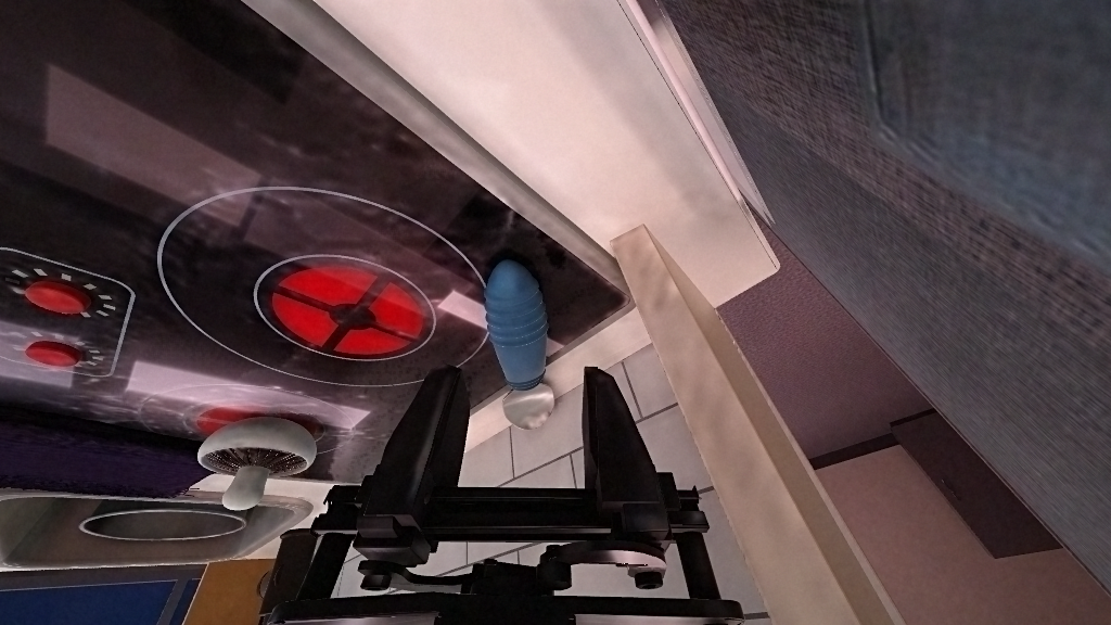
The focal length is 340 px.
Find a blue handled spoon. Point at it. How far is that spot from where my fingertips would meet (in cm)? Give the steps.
Where the fingertips would meet: at (524, 388), depth ~ 12.6 cm
Blue handled spoon: at (510, 318), depth ~ 12.6 cm
Forward = object depth - fingertip depth = 12.6 - 12.6 = 0.0 cm
Right of the fingertips ~ -0.6 cm
Down from the fingertips ~ -2.5 cm
Distance = sqrt(forward**2 + right**2 + down**2) = sqrt(0.0**2 + (-0.6)**2 + (-2.5)**2) = 2.6 cm
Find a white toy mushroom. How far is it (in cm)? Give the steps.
Position in the image: (255, 447)
Edges: (225, 474), (305, 428)
Apparent size = sqrt((305 - 225)**2 + (474 - 428)**2) = 92 px
Physical size ~ 4.5 cm
Distance = focal length * physical size / apparent size = 340 * 4.5 / 92 = 16.6 cm
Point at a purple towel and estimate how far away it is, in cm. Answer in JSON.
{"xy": [25, 447], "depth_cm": 15.2}
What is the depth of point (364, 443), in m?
0.218
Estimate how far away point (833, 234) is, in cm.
39.3
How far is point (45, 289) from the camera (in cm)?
10.2
